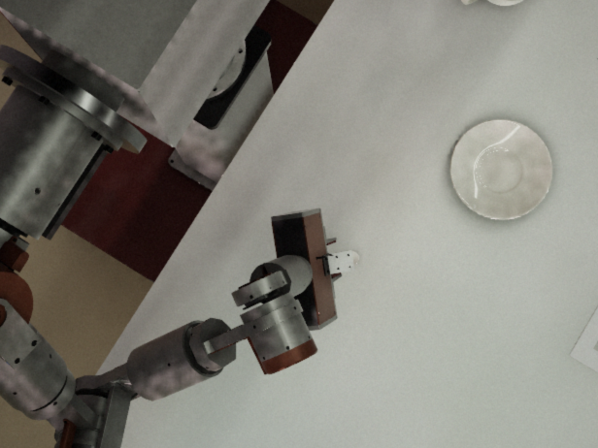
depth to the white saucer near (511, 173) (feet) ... 5.3
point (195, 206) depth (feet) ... 6.7
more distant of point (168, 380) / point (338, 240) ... point (338, 240)
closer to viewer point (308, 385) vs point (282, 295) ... point (282, 295)
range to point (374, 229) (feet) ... 5.3
